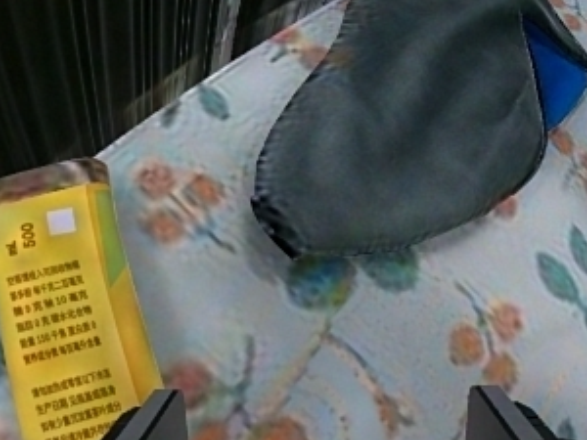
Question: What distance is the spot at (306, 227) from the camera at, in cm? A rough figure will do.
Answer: About 27 centimetres

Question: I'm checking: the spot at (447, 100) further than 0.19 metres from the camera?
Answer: Yes

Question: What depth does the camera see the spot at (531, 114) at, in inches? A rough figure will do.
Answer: About 14 inches

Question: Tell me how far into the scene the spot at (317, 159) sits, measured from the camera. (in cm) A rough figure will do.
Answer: About 30 centimetres

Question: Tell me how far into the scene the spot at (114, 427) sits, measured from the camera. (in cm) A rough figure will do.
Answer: About 12 centimetres

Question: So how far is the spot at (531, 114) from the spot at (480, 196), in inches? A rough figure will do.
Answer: About 3 inches

